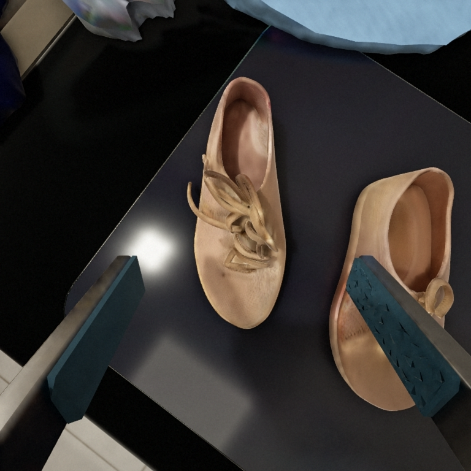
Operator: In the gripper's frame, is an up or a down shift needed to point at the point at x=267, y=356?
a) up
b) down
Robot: b
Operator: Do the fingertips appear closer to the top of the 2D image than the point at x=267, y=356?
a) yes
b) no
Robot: a
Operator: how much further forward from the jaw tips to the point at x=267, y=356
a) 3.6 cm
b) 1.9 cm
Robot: a
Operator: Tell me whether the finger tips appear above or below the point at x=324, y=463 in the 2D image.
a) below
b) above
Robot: b
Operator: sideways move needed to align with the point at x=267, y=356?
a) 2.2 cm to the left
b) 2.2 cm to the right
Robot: b
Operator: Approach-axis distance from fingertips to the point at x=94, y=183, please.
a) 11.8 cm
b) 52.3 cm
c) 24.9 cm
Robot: a
